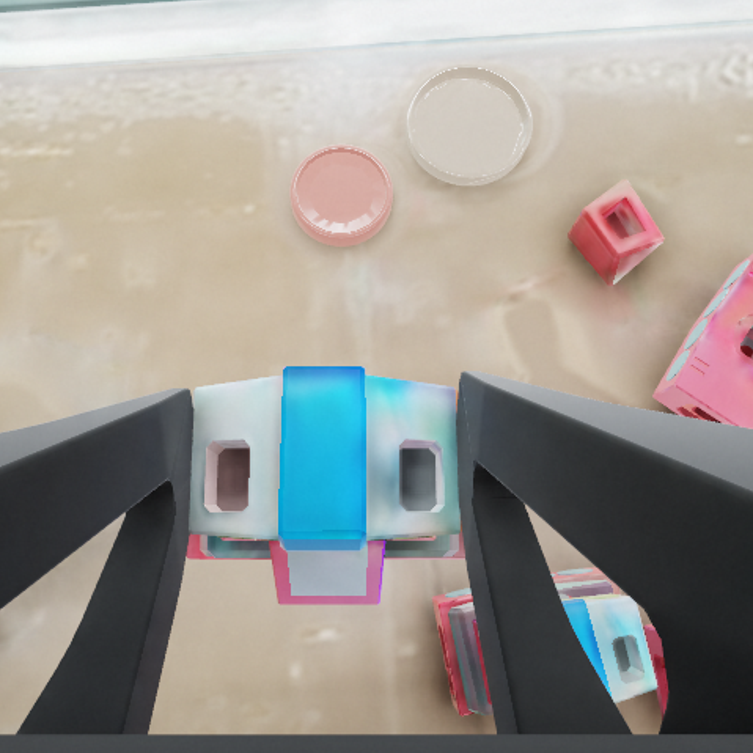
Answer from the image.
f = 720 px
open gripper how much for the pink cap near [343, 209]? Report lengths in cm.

3

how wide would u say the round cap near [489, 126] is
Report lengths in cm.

4

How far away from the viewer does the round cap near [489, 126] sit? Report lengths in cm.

24

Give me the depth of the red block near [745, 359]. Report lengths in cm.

19

